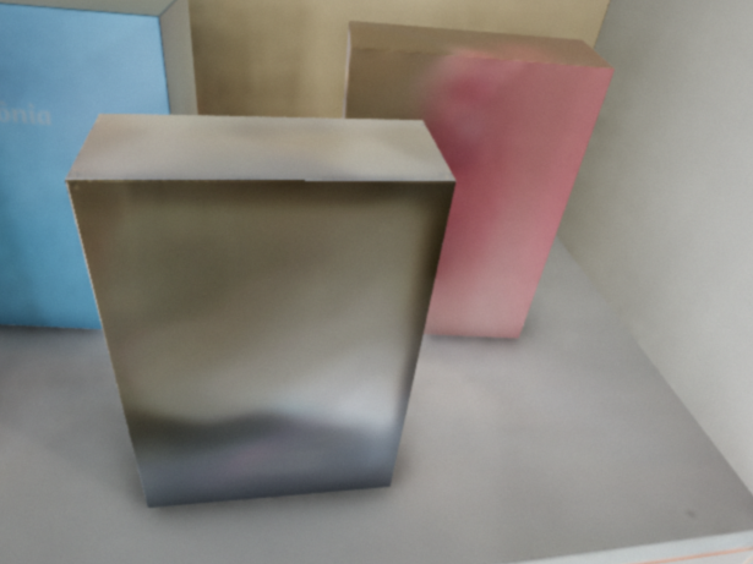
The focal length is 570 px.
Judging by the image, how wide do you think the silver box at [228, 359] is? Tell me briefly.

Best guess: 8.2 centimetres.

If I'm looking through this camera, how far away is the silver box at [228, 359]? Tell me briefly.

It's about 15.1 centimetres away.

